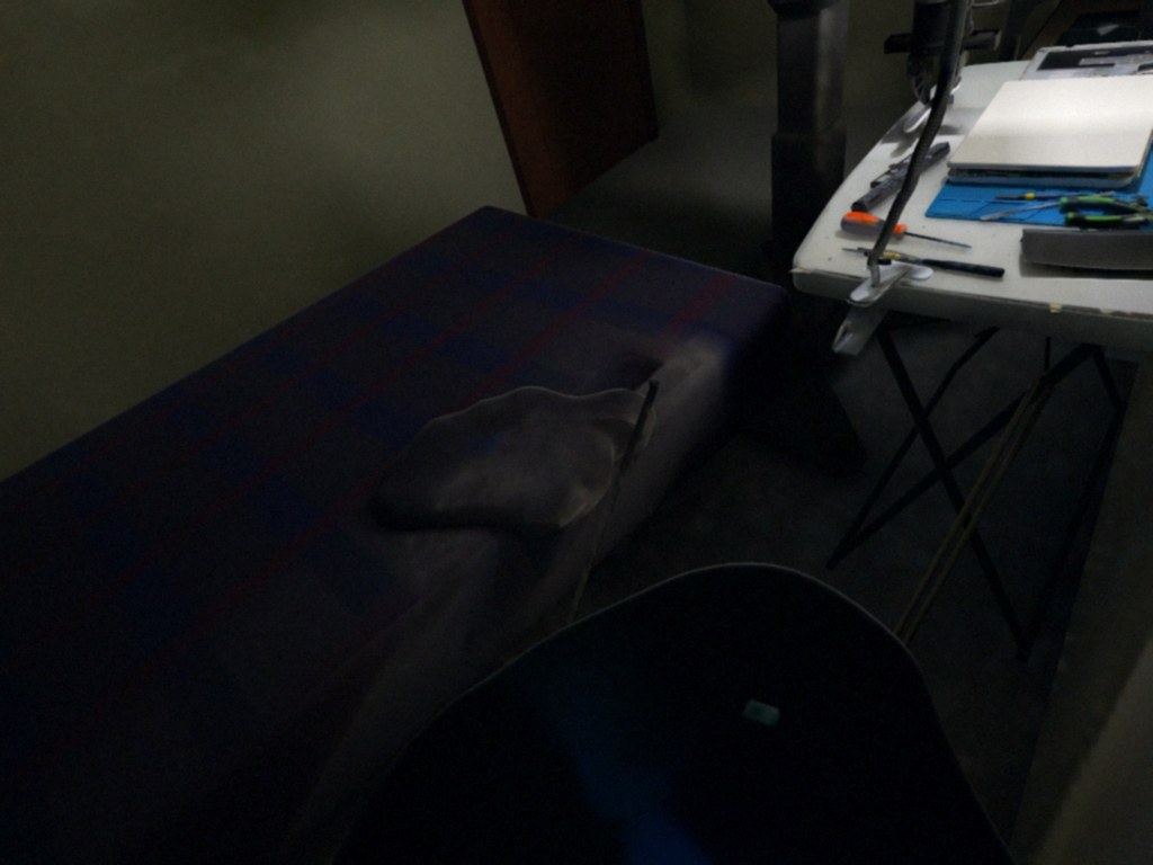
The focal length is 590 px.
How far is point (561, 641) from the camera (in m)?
0.70
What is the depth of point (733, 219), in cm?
234.9
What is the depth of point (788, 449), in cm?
137.4
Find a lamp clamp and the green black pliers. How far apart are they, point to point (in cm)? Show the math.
Lamp clamp: at (858, 324), depth ≈ 72.1 cm
Green black pliers: at (1138, 207), depth ≈ 65.8 cm
Difference across the image ≈ 31.0 cm
Depth difference = 72.1 - 65.8 = 6.3 cm
Total distance = √(difference across the image² + depth difference²) = √(31.0² + 6.3²) = 31.6 cm
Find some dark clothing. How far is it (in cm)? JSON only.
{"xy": [477, 452], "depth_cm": 91.7}
